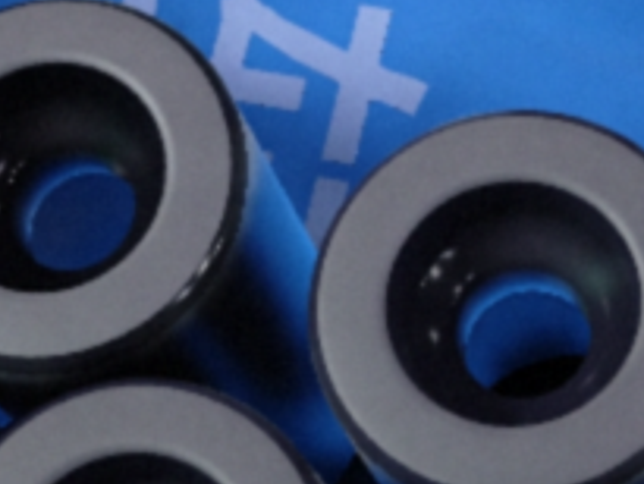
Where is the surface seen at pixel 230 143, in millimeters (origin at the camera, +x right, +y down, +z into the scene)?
(-12, -13, 368)

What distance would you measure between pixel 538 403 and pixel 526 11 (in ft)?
0.452

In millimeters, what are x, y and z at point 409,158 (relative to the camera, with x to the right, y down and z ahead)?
(11, -11, 363)

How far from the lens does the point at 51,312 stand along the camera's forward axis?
365 millimetres

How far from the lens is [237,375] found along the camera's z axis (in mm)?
396

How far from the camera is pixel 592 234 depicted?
14.39 inches

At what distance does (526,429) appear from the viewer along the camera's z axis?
0.351 meters

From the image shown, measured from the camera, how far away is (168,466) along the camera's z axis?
360 mm

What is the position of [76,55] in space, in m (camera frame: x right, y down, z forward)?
(-0.032, -0.024, 0.375)

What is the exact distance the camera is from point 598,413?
349mm

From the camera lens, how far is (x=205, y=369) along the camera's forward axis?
38.5 centimetres

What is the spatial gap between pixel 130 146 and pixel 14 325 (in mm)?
32

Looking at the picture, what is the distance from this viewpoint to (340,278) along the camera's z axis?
0.360m

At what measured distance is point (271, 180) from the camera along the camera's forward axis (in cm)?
39.1
